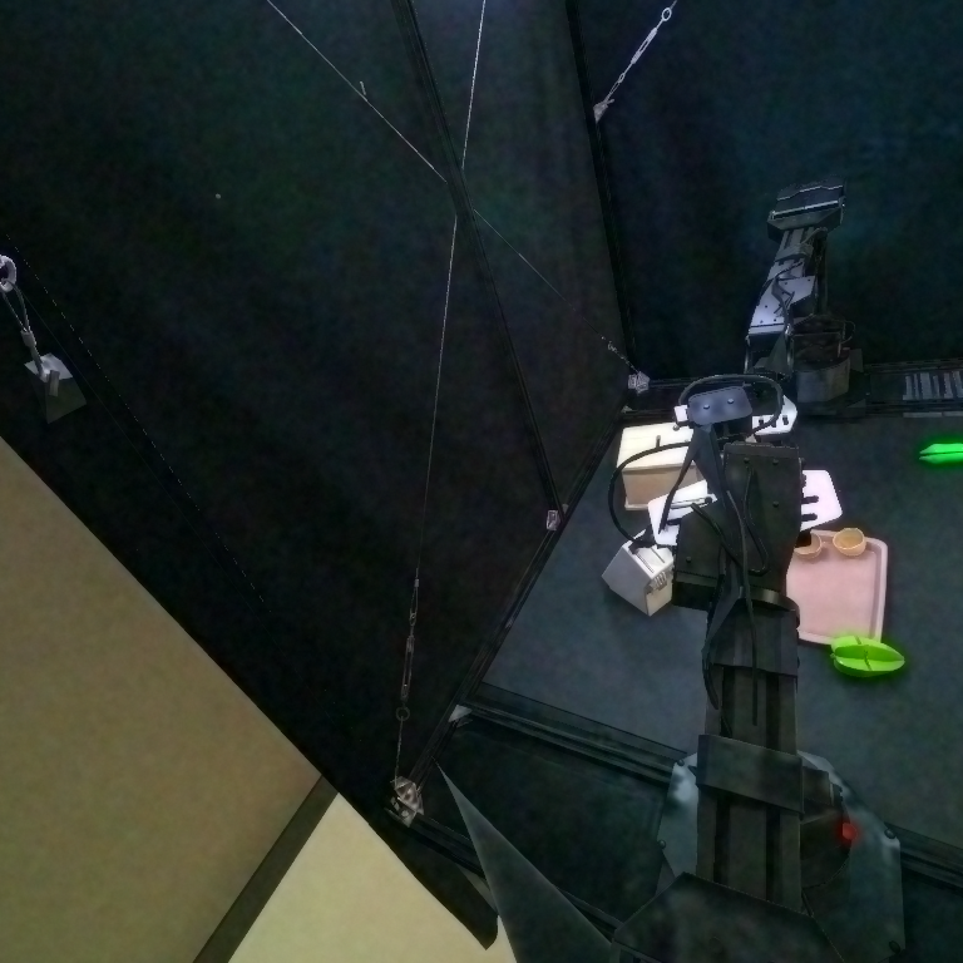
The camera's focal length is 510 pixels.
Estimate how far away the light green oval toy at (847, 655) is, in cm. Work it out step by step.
Real size ≈ 4.6 cm
Edge pixels: (844, 637), (851, 675)
Apparent size = √((851 − 844)² + (675 − 637)²) = 39 px
Depth = focal length × real size / apparent size = 510 × 4.6 / 39 = 60.2 cm
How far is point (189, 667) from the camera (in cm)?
119.6
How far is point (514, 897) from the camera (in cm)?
31.5
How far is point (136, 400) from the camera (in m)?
0.418
